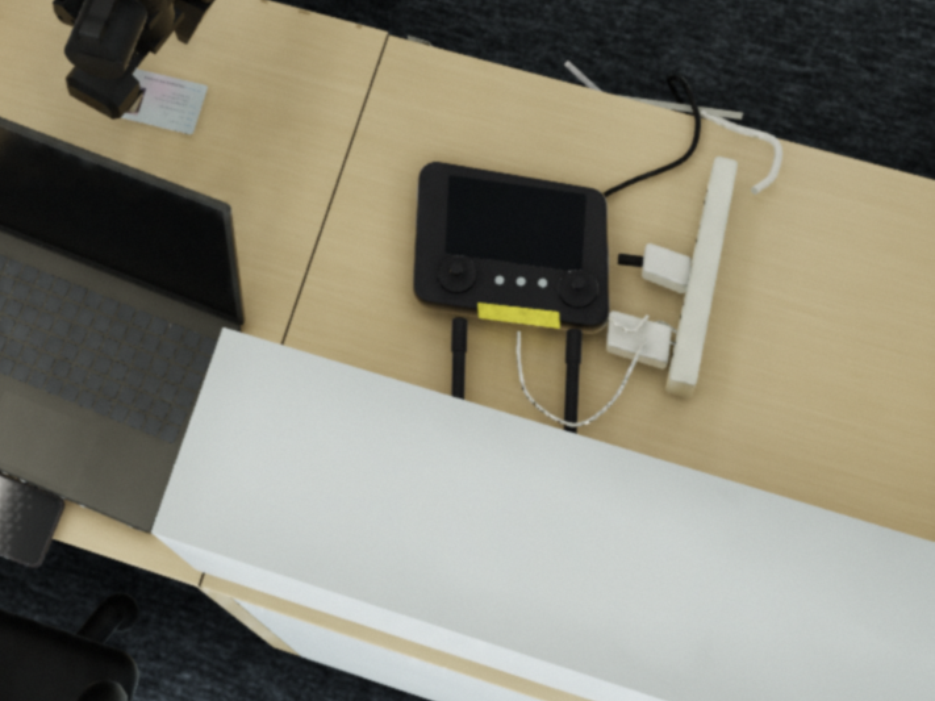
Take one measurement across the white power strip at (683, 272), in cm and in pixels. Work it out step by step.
Actual size ≈ 6.7 cm
Edge pixels: (643, 265), (715, 279)
Size in pixels = √((715 − 643)² + (279 − 265)²) = 73 px
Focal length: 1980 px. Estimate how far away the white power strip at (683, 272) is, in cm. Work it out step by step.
Distance = focal length × actual size ÷ size in pixels = 1980 × 6.7 ÷ 73 = 181.7 cm
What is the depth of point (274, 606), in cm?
184.0
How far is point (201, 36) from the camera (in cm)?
200.2
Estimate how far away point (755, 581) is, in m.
1.563
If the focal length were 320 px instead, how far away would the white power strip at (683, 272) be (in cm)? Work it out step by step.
Distance = focal length × actual size ÷ size in pixels = 320 × 6.7 ÷ 73 = 29.4 cm
